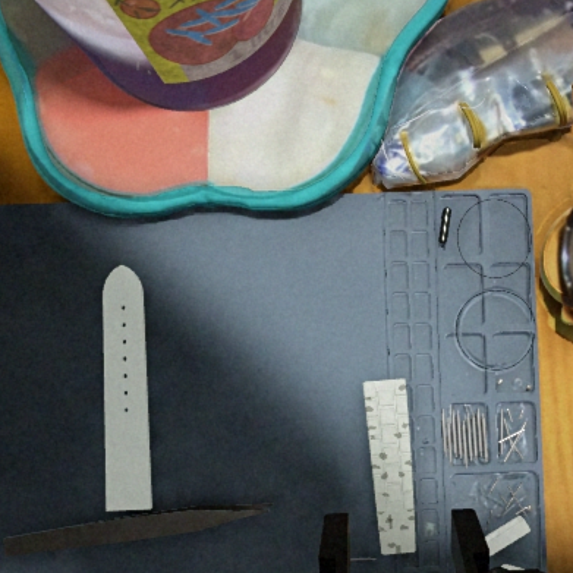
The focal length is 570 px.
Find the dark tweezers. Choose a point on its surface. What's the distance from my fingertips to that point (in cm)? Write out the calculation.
Where the fingertips would meet: pixel (400, 535), depth ~ 17.7 cm
Dark tweezers: pixel (170, 523), depth ~ 22.8 cm
Ahead = object depth - fingertip depth = 22.8 - 17.7 = 5.1 cm
Right of the fingertips ~ -9.0 cm
Down from the fingertips ~ 1.4 cm
Total distance = sqrt(ahead**2 + right**2 + down**2) = sqrt(5.1**2 + (-9.0)**2 + 1.4**2) = 10.4 cm
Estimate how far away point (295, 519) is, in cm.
23.6
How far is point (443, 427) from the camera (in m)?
0.236
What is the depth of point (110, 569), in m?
0.234
